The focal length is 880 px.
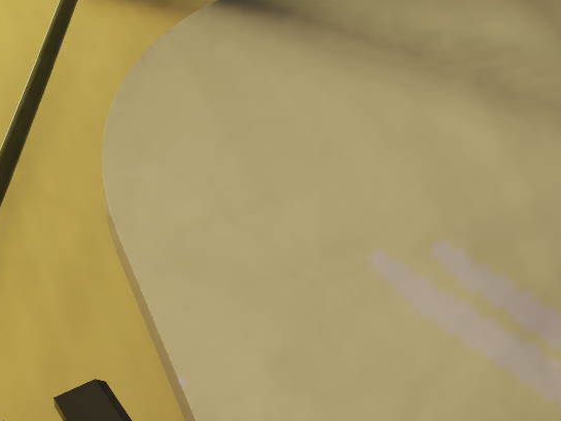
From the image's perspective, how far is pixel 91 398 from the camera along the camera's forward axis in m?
0.110

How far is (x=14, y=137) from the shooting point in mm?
165

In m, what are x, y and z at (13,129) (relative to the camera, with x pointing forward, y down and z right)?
(0.166, -0.015, -0.050)

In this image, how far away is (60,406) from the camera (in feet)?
0.358

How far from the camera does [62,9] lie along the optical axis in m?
0.194

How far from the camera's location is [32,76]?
0.584 feet

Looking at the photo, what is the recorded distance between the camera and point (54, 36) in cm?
18.8

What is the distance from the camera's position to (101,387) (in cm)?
11.2

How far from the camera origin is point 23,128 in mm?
167

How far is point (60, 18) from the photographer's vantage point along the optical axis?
0.630 feet
